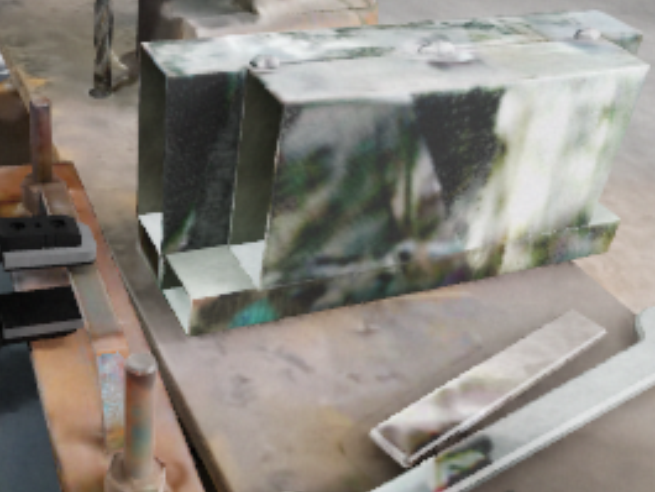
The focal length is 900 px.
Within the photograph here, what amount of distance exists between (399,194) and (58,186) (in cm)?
15.8

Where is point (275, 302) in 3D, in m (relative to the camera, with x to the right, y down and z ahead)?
(-0.025, 0.027, 0.428)

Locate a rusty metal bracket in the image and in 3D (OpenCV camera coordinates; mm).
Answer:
(92,399), at (-94, 61, 352)

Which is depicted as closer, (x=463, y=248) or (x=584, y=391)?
(x=584, y=391)

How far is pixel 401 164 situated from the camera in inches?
16.23

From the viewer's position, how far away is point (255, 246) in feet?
1.450

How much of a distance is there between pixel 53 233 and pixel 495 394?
20.4 centimetres

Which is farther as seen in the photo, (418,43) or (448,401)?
(418,43)

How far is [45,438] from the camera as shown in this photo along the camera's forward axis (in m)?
0.373

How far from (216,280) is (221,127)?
71mm

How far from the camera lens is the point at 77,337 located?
38.0 centimetres

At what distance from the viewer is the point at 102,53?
58.8 centimetres

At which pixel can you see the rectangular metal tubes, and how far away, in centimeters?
[411,142], 40.8 centimeters

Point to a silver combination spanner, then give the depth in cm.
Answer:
(651, 354), 44.9 cm

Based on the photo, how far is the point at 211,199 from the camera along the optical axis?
0.420 m

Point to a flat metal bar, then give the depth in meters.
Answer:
(480, 401), 0.401 meters

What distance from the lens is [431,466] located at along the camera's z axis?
363 mm

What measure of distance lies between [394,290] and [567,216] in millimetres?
105

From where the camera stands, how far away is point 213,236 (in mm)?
433

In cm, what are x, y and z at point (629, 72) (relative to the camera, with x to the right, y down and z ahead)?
(14.3, -8.3, 45.2)

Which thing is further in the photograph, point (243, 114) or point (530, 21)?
point (530, 21)
